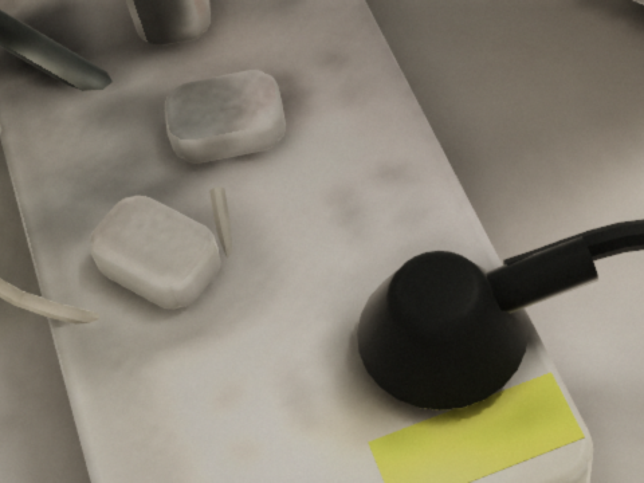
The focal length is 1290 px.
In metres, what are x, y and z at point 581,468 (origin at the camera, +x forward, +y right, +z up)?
(0.276, 0.056, -0.049)

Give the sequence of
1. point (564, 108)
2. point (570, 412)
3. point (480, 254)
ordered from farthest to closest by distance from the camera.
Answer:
point (564, 108)
point (480, 254)
point (570, 412)

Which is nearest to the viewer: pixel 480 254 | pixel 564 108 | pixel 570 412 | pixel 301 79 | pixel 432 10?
pixel 570 412

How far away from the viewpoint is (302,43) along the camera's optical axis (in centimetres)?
35.1

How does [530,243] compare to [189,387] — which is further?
[530,243]

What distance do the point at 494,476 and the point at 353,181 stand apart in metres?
0.09

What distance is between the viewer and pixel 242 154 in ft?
1.09

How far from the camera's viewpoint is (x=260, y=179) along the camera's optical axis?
1.076 feet

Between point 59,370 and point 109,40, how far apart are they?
0.303ft

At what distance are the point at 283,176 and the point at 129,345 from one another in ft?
0.19

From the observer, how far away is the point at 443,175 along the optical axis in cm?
32.1

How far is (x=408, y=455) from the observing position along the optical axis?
0.28m

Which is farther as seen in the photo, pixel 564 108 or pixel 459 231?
pixel 564 108

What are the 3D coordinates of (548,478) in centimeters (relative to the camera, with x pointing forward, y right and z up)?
(27.5, 4.8, -5.1)

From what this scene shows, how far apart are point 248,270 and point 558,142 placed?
108mm

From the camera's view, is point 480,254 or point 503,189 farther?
point 503,189

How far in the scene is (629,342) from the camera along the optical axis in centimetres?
33.1

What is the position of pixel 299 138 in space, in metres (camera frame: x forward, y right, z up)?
(0.333, -0.006, 0.027)

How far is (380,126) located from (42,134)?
9.1 cm

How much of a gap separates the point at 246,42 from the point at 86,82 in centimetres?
4.5

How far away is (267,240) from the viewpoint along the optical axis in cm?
31.7

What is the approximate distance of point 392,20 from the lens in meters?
0.40

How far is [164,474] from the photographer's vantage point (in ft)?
0.94
